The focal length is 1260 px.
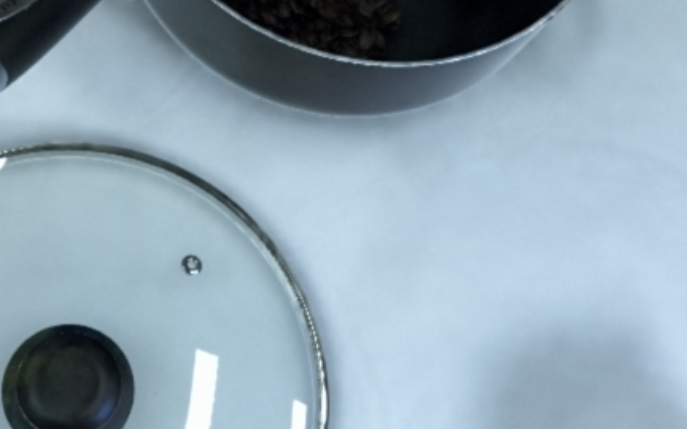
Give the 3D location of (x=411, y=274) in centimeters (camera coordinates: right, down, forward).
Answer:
(3.3, 3.0, 64.6)

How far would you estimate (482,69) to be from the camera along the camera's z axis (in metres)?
0.60

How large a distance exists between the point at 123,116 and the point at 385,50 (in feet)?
0.47

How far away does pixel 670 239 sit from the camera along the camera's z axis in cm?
68.2

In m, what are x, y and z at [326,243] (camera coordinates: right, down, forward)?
(-0.009, 0.015, 0.640)

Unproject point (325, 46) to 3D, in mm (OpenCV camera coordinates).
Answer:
(-10, -87, 653)

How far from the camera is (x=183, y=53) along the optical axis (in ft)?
2.13

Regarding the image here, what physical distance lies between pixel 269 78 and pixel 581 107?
19.0 cm

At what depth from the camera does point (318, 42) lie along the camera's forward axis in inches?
25.82

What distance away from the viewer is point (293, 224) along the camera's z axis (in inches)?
25.14

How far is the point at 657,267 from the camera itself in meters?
0.68

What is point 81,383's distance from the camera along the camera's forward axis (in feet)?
1.76

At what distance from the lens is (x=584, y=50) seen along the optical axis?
2.298ft

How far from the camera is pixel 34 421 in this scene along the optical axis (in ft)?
1.75
